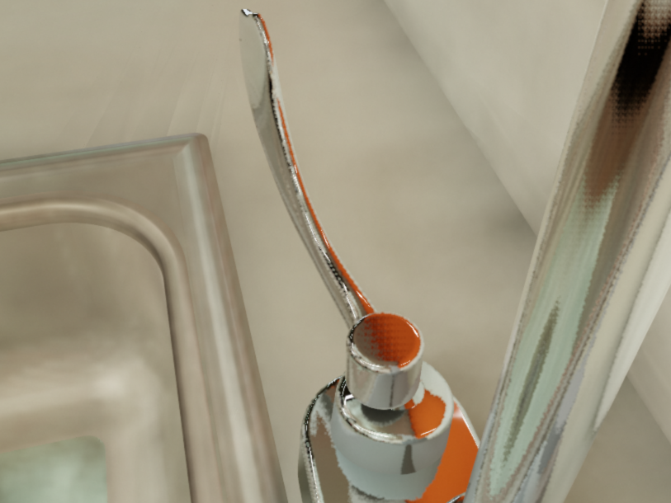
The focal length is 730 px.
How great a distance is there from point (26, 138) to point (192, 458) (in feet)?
0.637

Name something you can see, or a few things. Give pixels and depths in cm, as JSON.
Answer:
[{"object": "faucet handle", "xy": [386, 369], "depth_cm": 17.3}]

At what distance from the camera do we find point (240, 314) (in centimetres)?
26.9

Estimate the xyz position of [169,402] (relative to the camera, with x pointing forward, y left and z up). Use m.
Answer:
(0.350, 0.079, -0.072)

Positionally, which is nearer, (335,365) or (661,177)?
(661,177)

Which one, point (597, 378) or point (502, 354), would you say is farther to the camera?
point (502, 354)

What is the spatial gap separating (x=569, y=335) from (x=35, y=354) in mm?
328

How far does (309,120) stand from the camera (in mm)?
357

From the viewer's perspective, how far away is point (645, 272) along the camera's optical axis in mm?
80

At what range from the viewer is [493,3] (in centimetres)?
30.3

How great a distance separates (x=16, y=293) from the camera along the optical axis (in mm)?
338

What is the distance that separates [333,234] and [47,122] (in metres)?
0.159

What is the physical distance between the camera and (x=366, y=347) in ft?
0.578

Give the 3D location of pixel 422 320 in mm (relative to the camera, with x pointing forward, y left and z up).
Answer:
(269, -32, -25)

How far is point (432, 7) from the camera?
0.370 m

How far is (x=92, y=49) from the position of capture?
15.83 inches

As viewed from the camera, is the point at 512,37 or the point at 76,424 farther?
the point at 76,424

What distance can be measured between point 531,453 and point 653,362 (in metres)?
0.146
